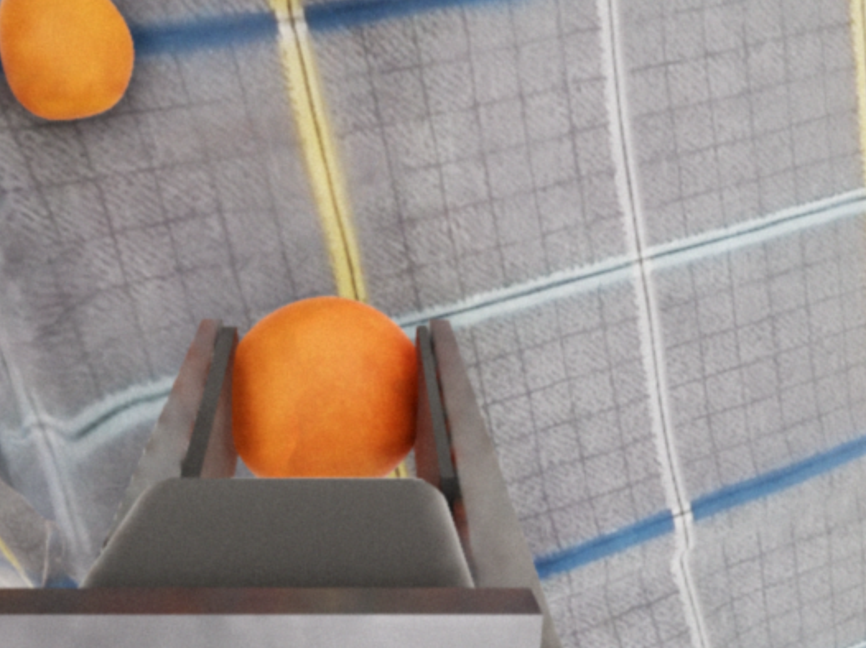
1. side-to-side offset of the orange egg-shaped fruit from fingertips
(in centimetres)
Something like 6.5 cm left.
2. Would a 10 cm advance of the TCP along its approach vector fall short of the orange egg-shaped fruit?
no
